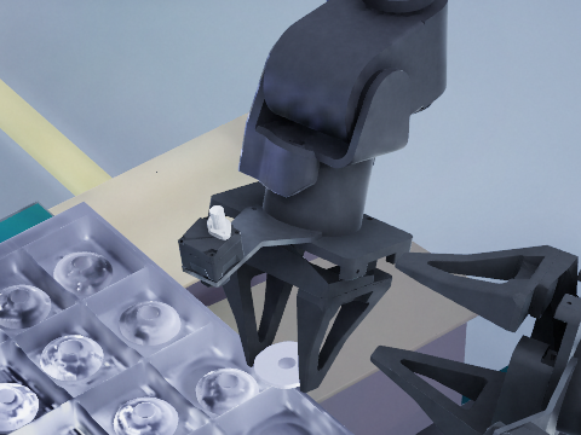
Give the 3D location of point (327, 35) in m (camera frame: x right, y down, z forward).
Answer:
(0.020, -0.100, 1.305)

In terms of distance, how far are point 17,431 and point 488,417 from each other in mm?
332

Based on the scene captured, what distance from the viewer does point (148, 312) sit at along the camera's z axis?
150.7cm

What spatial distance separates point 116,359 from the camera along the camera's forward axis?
1.485 m

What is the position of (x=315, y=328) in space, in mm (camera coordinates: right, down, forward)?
(14, 62, 1327)

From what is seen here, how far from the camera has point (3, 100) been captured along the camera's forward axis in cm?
295.1

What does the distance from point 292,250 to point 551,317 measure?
0.558ft

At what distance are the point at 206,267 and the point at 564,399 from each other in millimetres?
208

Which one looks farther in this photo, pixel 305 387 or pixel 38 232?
pixel 38 232

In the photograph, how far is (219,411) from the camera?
144.6 cm

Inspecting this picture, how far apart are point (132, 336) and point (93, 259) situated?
0.074m

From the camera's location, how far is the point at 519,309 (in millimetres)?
1169

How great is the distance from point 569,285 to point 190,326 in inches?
14.08

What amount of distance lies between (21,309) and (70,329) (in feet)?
0.111

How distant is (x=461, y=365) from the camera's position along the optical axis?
1.256 metres

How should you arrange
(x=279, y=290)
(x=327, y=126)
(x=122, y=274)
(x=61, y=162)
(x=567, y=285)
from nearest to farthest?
(x=567, y=285) < (x=327, y=126) < (x=279, y=290) < (x=122, y=274) < (x=61, y=162)

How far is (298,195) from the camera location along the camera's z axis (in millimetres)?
1315

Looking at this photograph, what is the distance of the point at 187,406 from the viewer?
1.441 meters

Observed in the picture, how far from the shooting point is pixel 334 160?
129.4 centimetres

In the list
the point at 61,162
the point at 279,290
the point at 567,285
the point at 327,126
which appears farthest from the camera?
the point at 61,162

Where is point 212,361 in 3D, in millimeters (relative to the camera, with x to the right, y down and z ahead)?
(-49, 90, 1483)

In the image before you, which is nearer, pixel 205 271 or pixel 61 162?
pixel 205 271
